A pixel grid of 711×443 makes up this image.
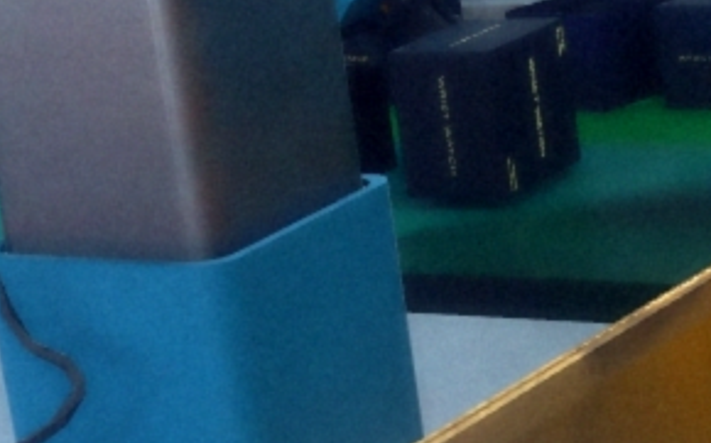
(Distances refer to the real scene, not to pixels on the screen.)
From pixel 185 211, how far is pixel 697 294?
221 mm

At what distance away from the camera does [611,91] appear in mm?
1550

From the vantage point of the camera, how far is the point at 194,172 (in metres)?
0.936

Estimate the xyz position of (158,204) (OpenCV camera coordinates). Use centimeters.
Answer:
(-8.3, -0.7, 94.7)

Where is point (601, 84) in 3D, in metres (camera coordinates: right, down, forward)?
(0.171, -0.095, 1.542)

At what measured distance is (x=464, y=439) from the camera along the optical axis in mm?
732

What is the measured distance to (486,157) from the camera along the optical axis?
133.1 centimetres

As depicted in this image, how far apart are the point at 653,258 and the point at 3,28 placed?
1.304 feet

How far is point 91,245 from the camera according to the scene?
3.200ft

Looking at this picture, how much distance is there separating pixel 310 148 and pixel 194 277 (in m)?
0.093

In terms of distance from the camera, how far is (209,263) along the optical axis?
937 mm

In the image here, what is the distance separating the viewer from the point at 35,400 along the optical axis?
1.009m

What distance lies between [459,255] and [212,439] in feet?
1.072

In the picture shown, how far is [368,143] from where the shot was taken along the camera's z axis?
1.451 metres
